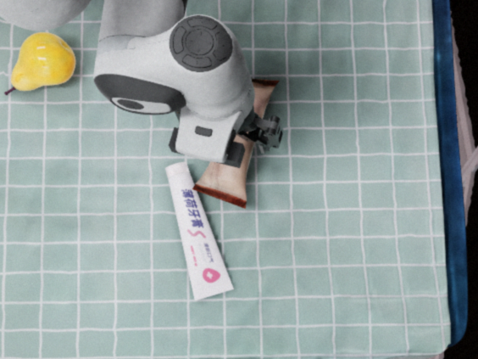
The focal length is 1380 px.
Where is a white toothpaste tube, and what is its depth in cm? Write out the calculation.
Position in the image: (208, 267)
Opposite edges: (178, 174), (214, 295)
Size in the image = sqrt((214 - 178)^2 + (295 - 174)^2) = 126 px
True size: about 17.0 cm
Depth = focal length * true size / size in the image = 1380 * 17.0 / 126 = 186.2 cm
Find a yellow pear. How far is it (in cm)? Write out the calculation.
Position in the image: (45, 67)
Opposite edges: (31, 35), (42, 86)
Size in the image = sqrt((42 - 31)^2 + (86 - 35)^2) = 52 px
True size: about 6.9 cm
Depth = focal length * true size / size in the image = 1380 * 6.9 / 52 = 183.1 cm
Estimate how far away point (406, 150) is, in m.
1.943
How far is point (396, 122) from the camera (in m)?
1.952
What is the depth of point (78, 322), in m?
1.835
